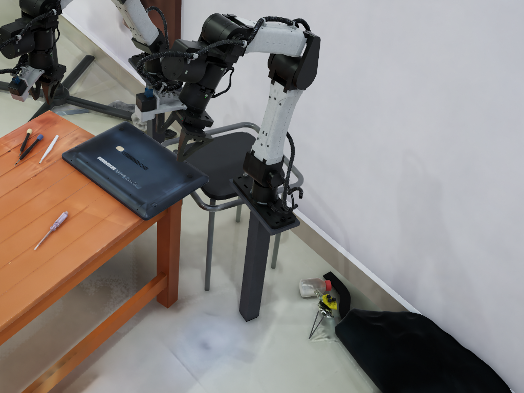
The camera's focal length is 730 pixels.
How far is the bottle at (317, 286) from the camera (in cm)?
219.0
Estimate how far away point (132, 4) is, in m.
1.89
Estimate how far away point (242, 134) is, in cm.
212.0
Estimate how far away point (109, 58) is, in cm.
291.2
